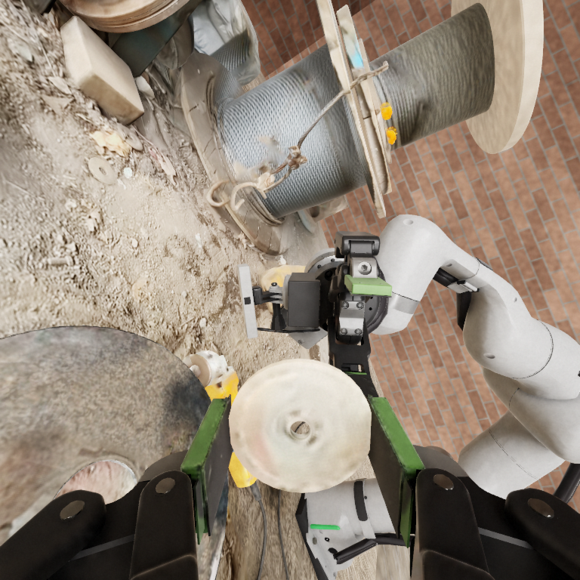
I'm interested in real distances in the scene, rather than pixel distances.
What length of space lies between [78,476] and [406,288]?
16.71 inches

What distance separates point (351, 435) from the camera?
0.350 ft

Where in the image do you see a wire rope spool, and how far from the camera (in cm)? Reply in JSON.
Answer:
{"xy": [469, 76], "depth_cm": 75.2}

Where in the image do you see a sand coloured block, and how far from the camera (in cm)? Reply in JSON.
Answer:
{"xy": [112, 94], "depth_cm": 53.8}

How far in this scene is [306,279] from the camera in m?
0.278

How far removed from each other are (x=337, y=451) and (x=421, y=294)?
336 mm

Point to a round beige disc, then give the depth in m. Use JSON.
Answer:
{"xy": [257, 448], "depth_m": 0.109}

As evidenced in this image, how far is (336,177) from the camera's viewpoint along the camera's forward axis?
2.967 feet

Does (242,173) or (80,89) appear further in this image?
(242,173)

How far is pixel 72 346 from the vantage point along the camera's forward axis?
29.6cm

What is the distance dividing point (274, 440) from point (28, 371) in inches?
11.10

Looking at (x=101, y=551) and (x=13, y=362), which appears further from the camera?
(x=13, y=362)

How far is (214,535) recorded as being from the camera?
0.358 metres

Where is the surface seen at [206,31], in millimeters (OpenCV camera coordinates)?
(-325, -1008, 1072)

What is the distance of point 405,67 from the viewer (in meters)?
0.780

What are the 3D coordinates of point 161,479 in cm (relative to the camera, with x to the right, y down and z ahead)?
(-3.3, 4.8, 7.0)

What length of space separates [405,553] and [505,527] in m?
1.866

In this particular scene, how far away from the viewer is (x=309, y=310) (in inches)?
10.89

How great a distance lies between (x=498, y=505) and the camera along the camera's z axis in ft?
0.222

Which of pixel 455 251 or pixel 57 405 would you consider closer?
pixel 57 405
